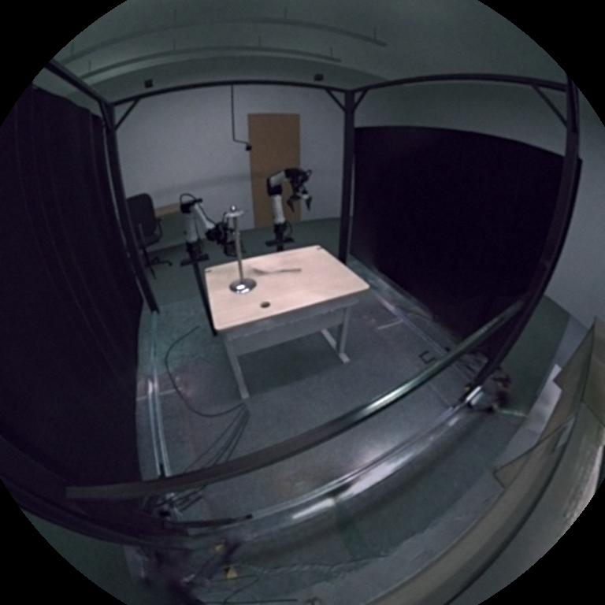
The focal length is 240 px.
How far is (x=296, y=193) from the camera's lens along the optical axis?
1274 millimetres

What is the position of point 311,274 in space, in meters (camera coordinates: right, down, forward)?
(0.051, -0.157, 1.343)

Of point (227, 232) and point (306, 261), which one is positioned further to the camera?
point (306, 261)

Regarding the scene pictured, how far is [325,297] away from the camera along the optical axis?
1164mm

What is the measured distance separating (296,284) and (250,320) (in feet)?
1.127

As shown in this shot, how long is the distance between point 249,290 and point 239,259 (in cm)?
16.6

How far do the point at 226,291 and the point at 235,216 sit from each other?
1.330ft

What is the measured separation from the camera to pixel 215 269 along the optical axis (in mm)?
1417

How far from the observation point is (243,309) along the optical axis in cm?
109.2

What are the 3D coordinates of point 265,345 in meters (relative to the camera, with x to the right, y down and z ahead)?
(-0.216, 0.247, 1.363)

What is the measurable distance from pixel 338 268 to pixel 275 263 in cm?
38.3

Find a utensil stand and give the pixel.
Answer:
[245,286]

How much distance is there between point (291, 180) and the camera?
1.284m

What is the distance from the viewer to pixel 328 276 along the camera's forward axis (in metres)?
1.328

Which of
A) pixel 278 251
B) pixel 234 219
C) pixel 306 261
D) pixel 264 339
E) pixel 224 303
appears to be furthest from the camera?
pixel 278 251

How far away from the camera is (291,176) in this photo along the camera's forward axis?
126.5 centimetres

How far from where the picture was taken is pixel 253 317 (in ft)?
3.421

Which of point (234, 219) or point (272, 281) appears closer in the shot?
point (234, 219)
